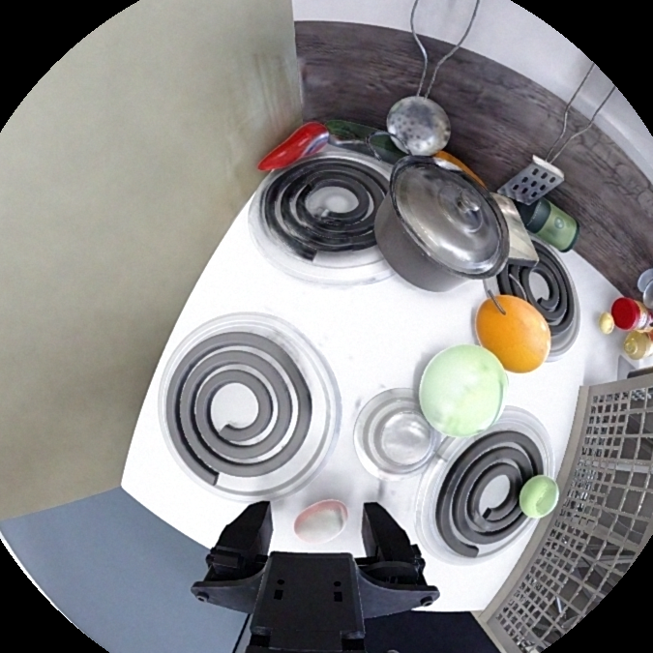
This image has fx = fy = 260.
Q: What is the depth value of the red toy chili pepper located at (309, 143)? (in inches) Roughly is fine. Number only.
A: 7
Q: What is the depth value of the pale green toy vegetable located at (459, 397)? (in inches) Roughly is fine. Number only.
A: 4
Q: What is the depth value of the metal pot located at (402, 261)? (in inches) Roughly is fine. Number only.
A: 6
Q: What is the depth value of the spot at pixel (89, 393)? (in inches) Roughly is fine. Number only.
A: 4
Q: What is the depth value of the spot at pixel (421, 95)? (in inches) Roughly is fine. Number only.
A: 6
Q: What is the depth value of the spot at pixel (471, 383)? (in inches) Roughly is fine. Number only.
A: 4
